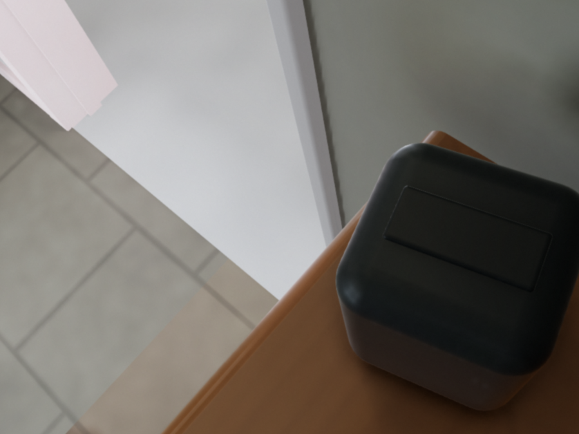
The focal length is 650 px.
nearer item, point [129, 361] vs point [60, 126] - Point [129, 361]
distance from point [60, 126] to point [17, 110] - 120 mm
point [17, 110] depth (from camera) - 1357 mm
